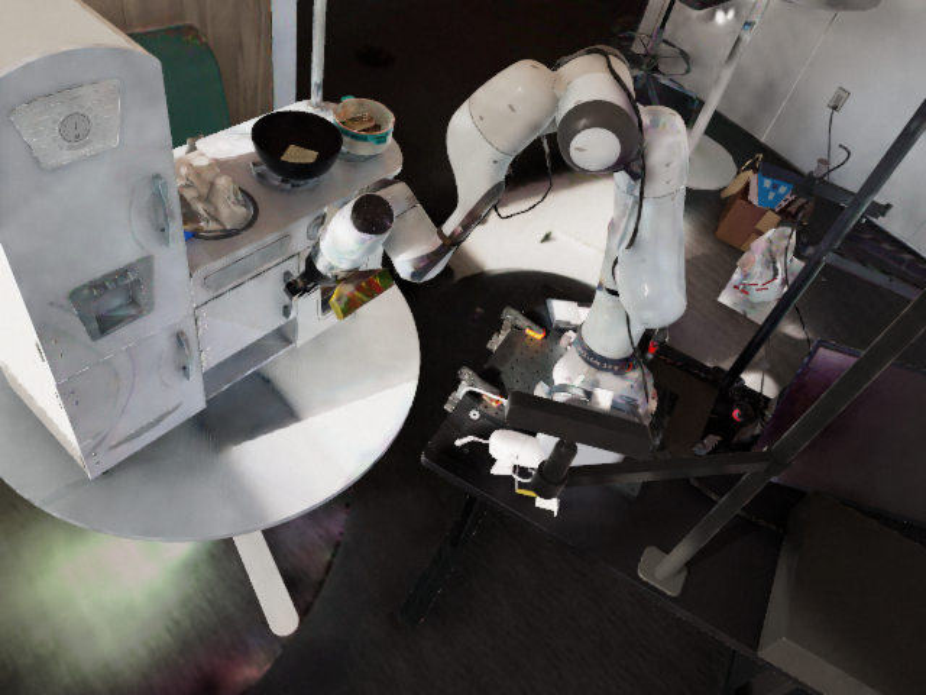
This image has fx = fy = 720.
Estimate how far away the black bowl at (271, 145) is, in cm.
139.1
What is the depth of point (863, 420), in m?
1.37
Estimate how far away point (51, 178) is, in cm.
90.3
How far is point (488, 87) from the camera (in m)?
1.02
